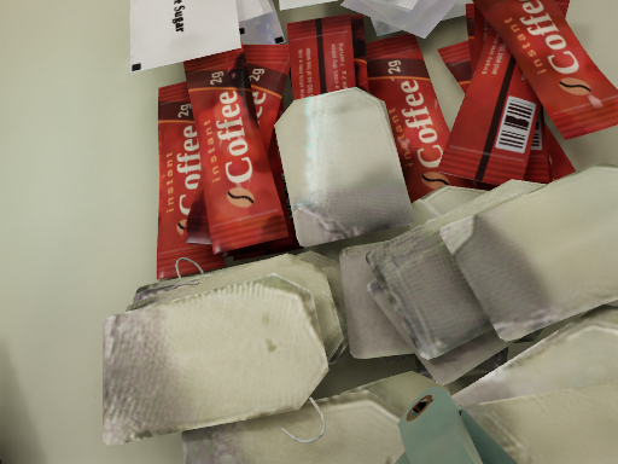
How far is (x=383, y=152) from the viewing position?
0.221 meters

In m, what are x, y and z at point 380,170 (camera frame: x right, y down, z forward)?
(0.023, -0.020, 0.216)

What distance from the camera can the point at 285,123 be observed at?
0.765ft

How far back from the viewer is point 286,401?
0.170 m

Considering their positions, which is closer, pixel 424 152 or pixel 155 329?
pixel 155 329

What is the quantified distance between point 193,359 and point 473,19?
180mm

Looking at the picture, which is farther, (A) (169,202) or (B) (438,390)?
(A) (169,202)

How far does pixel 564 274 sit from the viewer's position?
17.5cm

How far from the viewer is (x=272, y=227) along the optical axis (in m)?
0.220

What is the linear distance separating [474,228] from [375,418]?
5.8 centimetres

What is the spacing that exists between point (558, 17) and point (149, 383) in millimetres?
186

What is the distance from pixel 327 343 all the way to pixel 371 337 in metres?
0.016

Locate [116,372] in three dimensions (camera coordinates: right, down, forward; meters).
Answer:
(-0.052, 0.038, 0.180)

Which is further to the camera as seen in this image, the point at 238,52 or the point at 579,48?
the point at 238,52

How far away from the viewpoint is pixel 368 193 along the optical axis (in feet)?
0.693

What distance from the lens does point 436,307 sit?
0.181 metres

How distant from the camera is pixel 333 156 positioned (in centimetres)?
22.2
